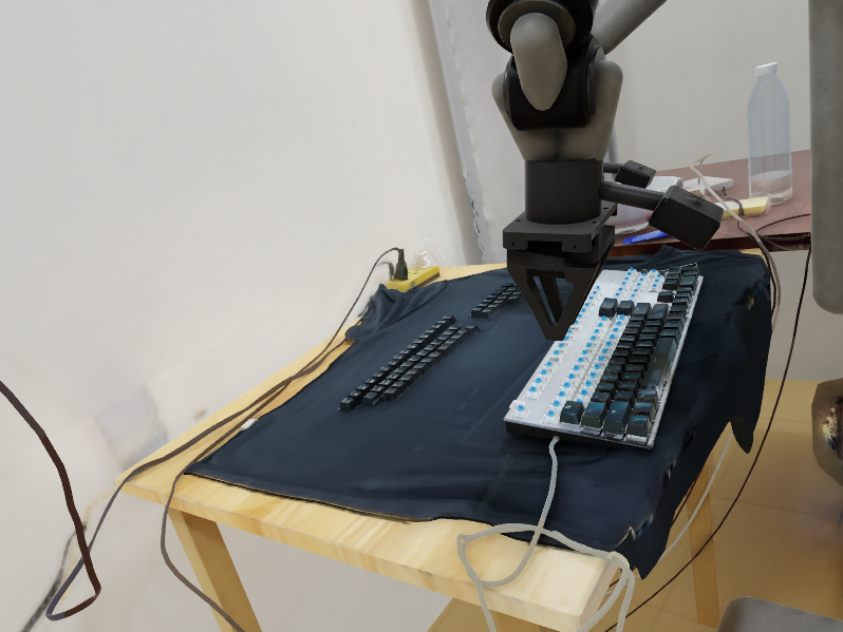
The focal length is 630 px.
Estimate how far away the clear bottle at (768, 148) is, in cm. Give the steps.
True size: about 20.3 cm
Opposite edges: (767, 74), (770, 204)
Size in the image = sqrt((770 - 767)^2 + (204 - 74)^2) = 130 px
Distance = focal length * true size / size in the image = 630 * 20.3 / 130 = 98.4 cm
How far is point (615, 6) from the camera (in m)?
0.836
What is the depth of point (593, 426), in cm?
56.9
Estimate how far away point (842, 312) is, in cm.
52.6
